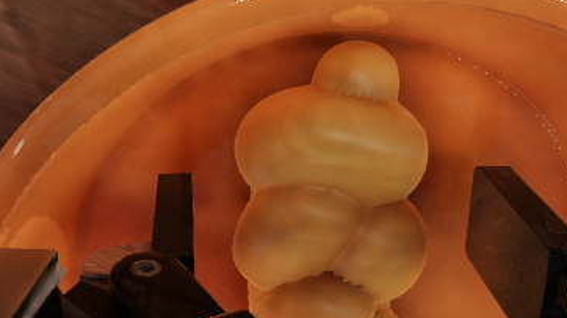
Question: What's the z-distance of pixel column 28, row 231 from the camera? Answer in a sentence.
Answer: The camera is 152 millimetres from pixel column 28, row 231.

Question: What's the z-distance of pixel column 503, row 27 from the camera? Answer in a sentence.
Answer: The camera is 146 millimetres from pixel column 503, row 27.

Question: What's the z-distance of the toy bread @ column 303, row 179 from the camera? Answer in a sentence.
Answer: The camera is 149 millimetres from the toy bread @ column 303, row 179.

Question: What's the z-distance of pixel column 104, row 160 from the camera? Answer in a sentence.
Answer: The camera is 167 millimetres from pixel column 104, row 160.

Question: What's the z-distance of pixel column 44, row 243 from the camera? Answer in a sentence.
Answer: The camera is 163 millimetres from pixel column 44, row 243.

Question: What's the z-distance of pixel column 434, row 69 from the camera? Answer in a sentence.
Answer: The camera is 170 millimetres from pixel column 434, row 69.

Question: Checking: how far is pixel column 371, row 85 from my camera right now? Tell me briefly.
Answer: Looks like 152 millimetres.

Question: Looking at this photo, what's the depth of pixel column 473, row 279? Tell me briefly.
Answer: Somewhere near 191 millimetres.

